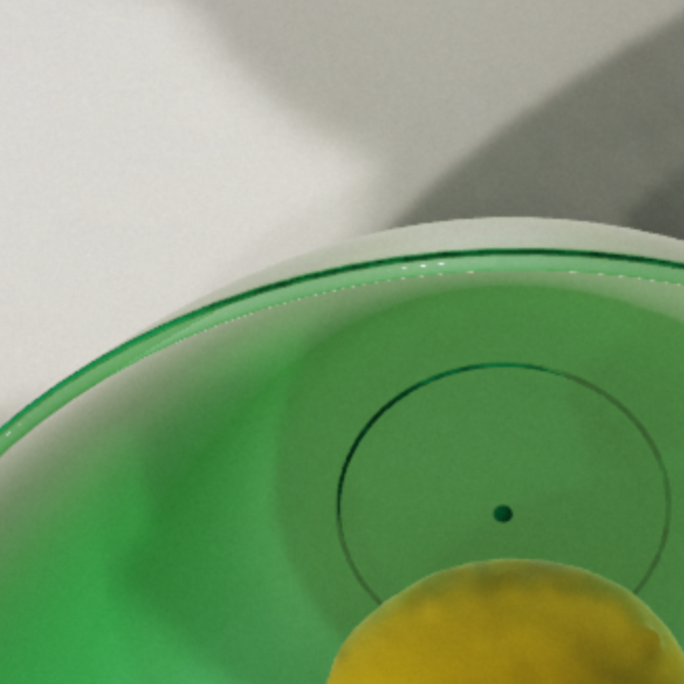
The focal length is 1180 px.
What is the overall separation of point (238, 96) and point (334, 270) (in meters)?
0.089

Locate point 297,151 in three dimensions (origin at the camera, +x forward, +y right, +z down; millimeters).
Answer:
(188, -7, -30)

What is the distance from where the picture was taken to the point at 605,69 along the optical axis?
17.8 centimetres

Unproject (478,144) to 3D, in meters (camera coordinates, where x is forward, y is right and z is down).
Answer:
(0.184, 0.022, -0.031)

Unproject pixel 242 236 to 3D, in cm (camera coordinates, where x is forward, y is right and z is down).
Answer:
(19.5, -1.6, -1.7)

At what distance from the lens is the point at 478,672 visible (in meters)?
0.171

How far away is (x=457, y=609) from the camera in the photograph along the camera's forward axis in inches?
7.14

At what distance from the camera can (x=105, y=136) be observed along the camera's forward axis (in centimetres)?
19.1

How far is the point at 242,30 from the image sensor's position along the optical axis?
182 millimetres

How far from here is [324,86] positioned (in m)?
0.184

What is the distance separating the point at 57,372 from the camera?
0.681 ft

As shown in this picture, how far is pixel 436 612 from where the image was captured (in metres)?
0.183

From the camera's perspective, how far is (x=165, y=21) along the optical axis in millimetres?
183
